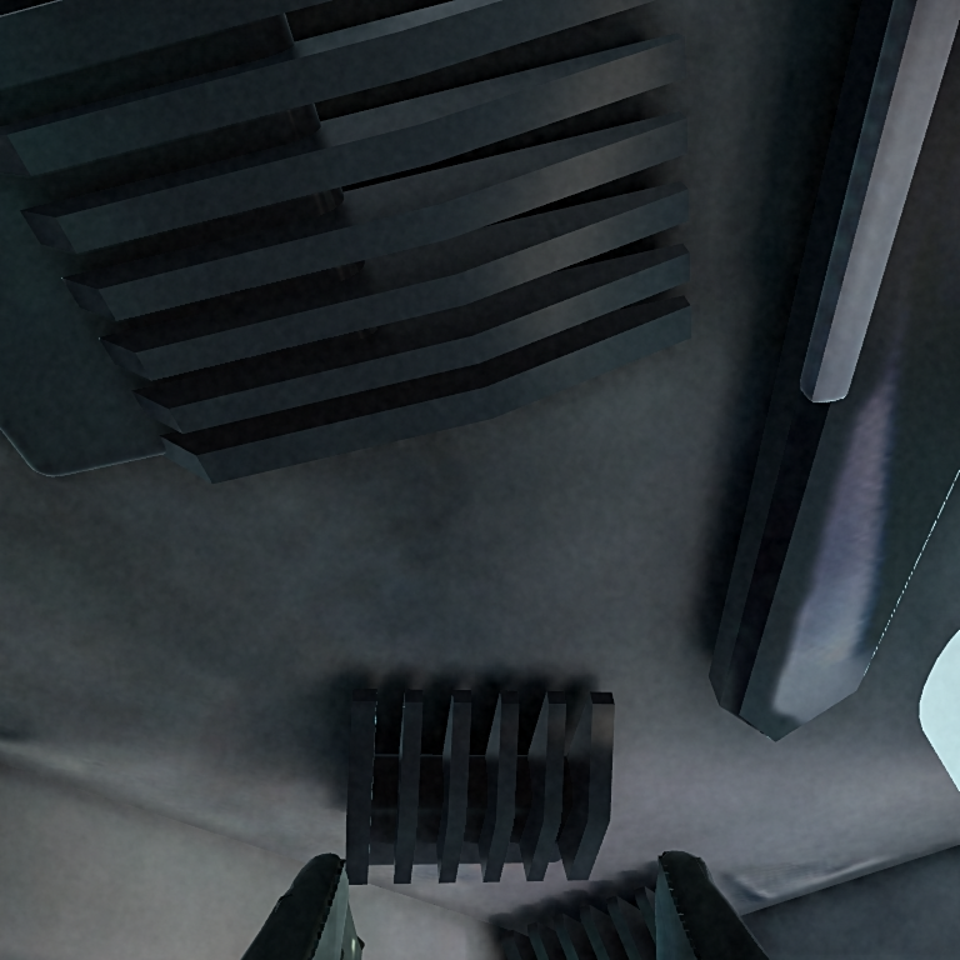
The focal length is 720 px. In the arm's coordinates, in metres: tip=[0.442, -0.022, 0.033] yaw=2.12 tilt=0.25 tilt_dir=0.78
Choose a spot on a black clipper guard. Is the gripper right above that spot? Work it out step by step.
Black clipper guard: pixel (478, 796)
Going straight down, the gripper lands at: (498, 826)
Error right in the image ≈ -0.002 m
Error up in the image ≈ -0.003 m
Image right, in the arm's axes = (cos(yaw), sin(yaw)) = (cos(2.12), sin(2.12)) = (-0.522, 0.853)
Image up, in the arm's axes = (-sin(yaw), cos(yaw)) = (-0.853, -0.522)
Move = error right × image right + error up × image up = -0.002 × (-0.522, 0.853) + (-0.003) × (-0.853, -0.522) = (0.004, 0.000) m
New position = tip + move = (0.442, -0.022) + (0.004, 0.000) = (0.446, -0.022) m
Distance to move = √(0.004² + 0.000²) = 0.004 m
Lined up (within 0.02 m)? 0.004 < 0.02, so yes
